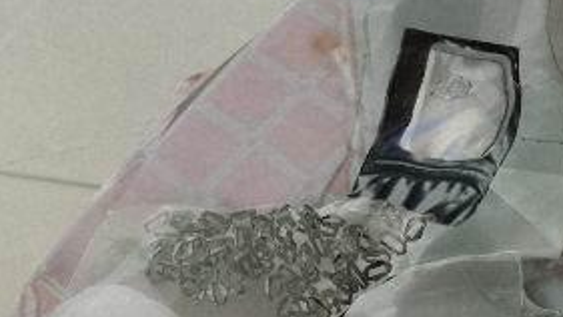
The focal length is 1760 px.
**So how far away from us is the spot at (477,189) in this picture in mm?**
Approx. 743 millimetres.

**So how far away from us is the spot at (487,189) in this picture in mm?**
Approx. 745 millimetres.

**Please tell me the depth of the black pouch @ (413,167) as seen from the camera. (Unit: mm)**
Approx. 755 millimetres.

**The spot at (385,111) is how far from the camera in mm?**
Approx. 777 millimetres.

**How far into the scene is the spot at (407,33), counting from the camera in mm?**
Approx. 791 millimetres.

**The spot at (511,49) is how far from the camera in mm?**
Approx. 777 millimetres.

